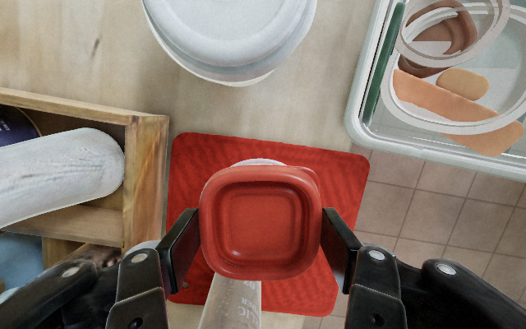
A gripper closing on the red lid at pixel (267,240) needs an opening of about six centimetres.
